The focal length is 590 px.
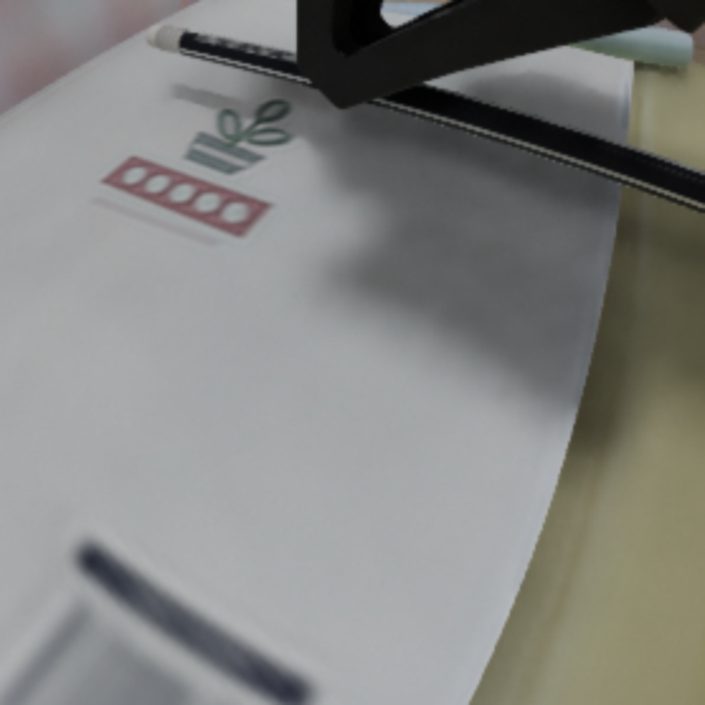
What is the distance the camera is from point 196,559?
0.234 feet

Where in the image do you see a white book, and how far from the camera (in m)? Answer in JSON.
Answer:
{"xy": [297, 528], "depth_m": 0.075}

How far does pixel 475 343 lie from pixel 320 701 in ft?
0.189

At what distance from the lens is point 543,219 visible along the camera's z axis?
112 mm

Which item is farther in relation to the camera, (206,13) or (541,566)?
(206,13)

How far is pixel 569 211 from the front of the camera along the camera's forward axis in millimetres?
113

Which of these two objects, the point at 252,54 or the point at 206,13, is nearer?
the point at 252,54

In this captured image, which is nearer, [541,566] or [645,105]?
[541,566]

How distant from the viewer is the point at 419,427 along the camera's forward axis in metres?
0.084

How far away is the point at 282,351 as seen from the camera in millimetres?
93

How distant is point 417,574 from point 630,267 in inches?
3.37

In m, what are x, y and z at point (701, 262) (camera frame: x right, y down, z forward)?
(0.082, -0.016, 0.120)

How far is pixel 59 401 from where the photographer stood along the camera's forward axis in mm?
86

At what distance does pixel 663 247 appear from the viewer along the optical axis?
0.124 m

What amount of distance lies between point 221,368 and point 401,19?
0.159m

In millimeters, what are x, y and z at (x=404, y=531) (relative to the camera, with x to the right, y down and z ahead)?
(7, 23, 74)

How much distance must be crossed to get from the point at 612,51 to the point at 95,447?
0.689ft

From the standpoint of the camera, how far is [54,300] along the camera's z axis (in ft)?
0.327
